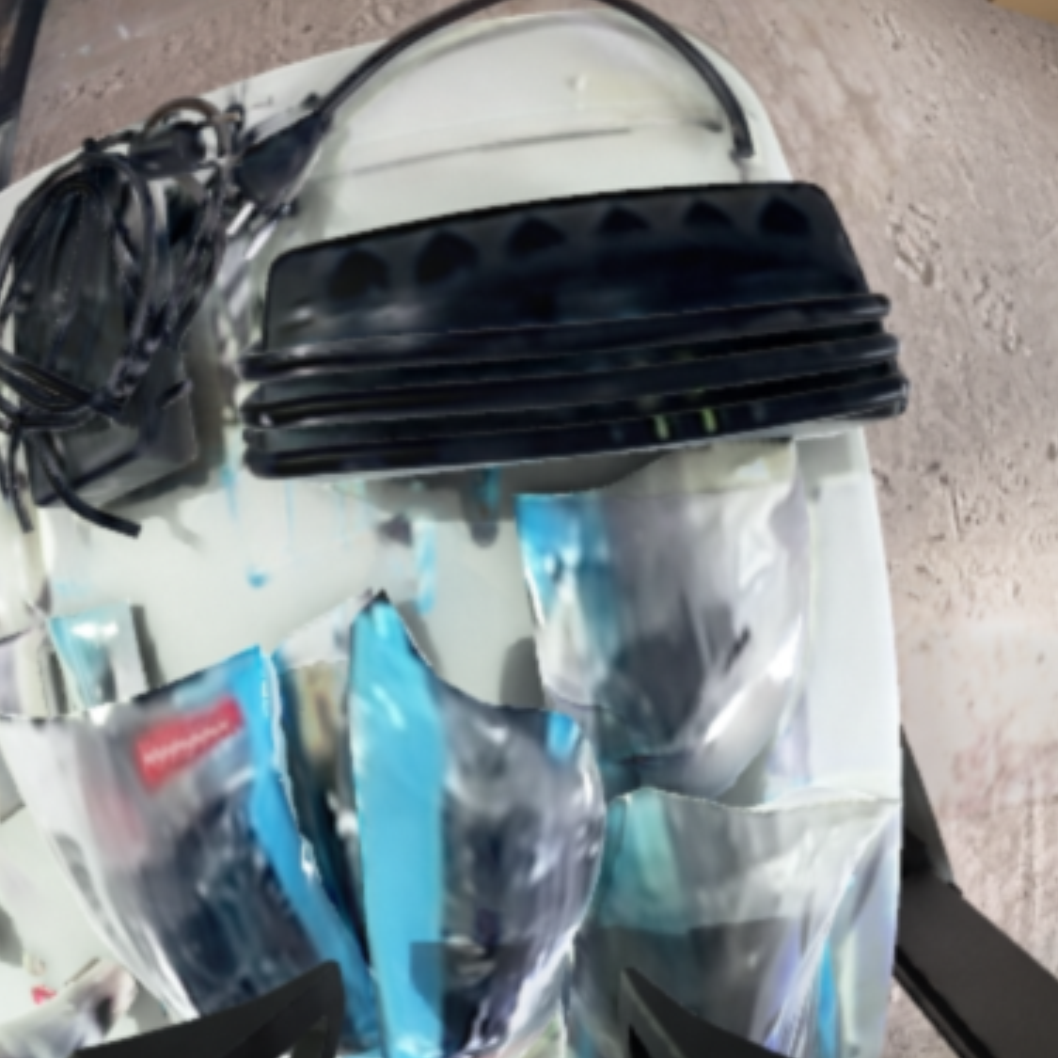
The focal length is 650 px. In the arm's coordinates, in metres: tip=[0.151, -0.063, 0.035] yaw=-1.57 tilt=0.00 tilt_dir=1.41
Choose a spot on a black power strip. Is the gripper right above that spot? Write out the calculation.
Black power strip: at (447, 373)
Going straight down, the gripper lands at: (484, 942)
Gap right in the picture: about -0.010 m
Gap up in the picture: about 0.145 m
Picture right, in the arm's axes = (cos(yaw), sin(yaw)) = (cos(-1.57), sin(-1.57)) = (0.001, -1.000)
Picture up, in the arm's axes = (-sin(yaw), cos(yaw)) = (1.000, 0.001)
Move = gap right * picture right + gap up * picture up = -0.010 * (0.001, -1.000) + 0.145 * (1.000, 0.001) = (0.145, 0.010) m
New position = tip + move = (0.151, -0.063) + (0.145, 0.010) = (0.296, -0.053) m
Distance to move = sqrt(0.145^2 + 0.010^2) = 0.145 m
Lined up (within 0.02 m)? 0.145 >= 0.02, so no
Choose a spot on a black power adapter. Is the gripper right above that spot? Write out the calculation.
Black power adapter: at (63, 314)
Going straight down, the gripper lands at: (484, 942)
Gap right in the picture: about -0.137 m
Gap up in the picture: about 0.174 m
Picture right, in the arm's axes = (cos(yaw), sin(yaw)) = (cos(-1.57), sin(-1.57)) = (0.001, -1.000)
Picture up, in the arm's axes = (-sin(yaw), cos(yaw)) = (1.000, 0.001)
Move = gap right * picture right + gap up * picture up = -0.137 * (0.001, -1.000) + 0.174 * (1.000, 0.001) = (0.174, 0.137) m
New position = tip + move = (0.151, -0.063) + (0.174, 0.137) = (0.325, 0.074) m
Distance to move = sqrt(0.174^2 + 0.137^2) = 0.221 m
Lined up (within 0.02 m)? 0.221 >= 0.02, so no
